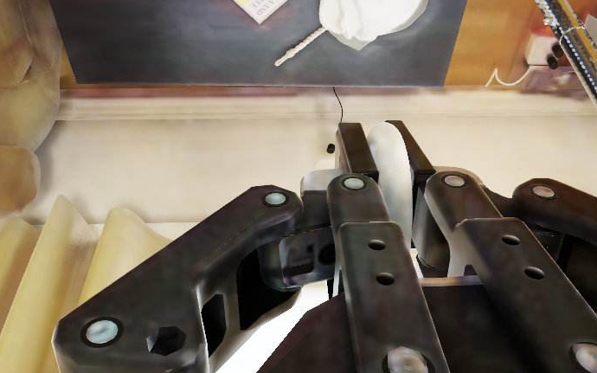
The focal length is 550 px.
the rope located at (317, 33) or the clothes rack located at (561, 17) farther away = rope
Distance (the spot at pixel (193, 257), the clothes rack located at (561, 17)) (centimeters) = 54
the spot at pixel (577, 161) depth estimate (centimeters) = 173
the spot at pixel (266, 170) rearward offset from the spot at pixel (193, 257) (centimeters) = 159
